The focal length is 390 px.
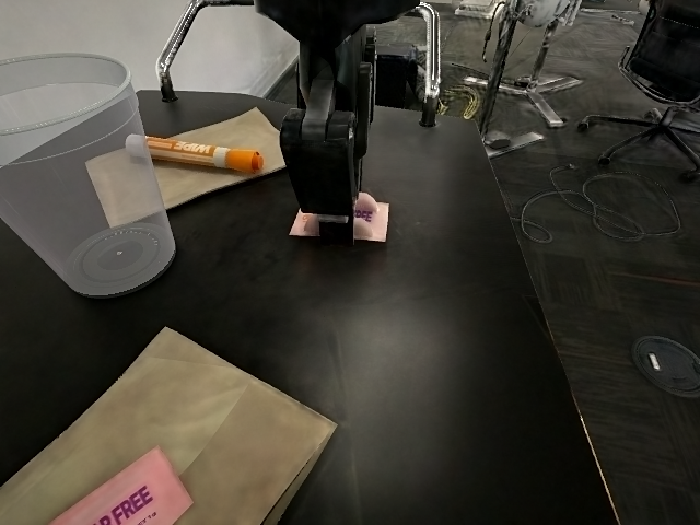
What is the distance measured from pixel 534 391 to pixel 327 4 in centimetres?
19.5

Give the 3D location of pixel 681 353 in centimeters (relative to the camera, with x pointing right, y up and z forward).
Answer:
(114.6, -31.5, 135.9)

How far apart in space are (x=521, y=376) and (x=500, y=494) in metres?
0.060

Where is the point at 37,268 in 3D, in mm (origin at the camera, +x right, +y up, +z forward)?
(-203, -4, 256)

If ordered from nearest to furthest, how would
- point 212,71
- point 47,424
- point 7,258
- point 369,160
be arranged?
point 47,424, point 7,258, point 369,160, point 212,71

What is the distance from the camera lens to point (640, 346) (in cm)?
137.7

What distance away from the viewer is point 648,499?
104.8 centimetres

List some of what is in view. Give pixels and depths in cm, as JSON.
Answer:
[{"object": "orange marker", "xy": [160, 149], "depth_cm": 33.1}, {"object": "tan paper", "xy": [281, 438], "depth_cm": 17.4}, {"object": "clear cup", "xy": [55, 143], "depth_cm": 16.4}]

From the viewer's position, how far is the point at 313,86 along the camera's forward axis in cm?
16.0

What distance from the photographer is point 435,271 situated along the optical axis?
255 millimetres

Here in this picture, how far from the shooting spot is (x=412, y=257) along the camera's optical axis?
0.866 feet

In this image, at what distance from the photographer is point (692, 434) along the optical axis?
1169mm

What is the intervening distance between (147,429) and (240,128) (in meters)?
0.291

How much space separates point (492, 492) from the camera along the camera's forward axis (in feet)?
0.543

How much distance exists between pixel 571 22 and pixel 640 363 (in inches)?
55.69

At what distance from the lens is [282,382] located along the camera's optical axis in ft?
0.658

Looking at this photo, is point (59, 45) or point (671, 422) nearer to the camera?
point (59, 45)

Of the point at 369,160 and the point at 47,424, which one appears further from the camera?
the point at 369,160
